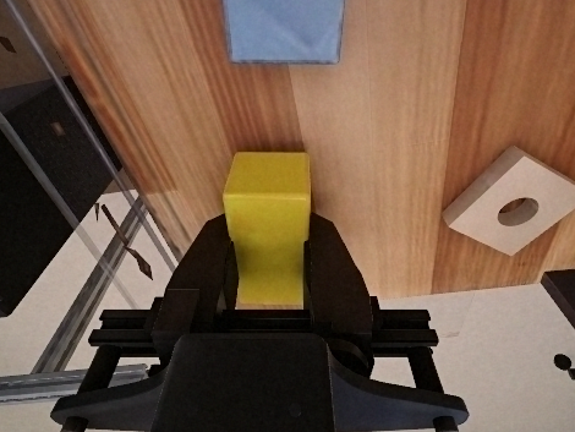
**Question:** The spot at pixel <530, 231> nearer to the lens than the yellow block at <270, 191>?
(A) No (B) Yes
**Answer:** (A) No

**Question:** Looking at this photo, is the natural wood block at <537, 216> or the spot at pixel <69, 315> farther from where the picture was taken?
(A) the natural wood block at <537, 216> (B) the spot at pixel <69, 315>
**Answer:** (B) the spot at pixel <69, 315>

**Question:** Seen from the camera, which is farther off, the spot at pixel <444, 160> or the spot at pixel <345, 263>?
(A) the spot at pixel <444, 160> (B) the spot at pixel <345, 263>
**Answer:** (A) the spot at pixel <444, 160>

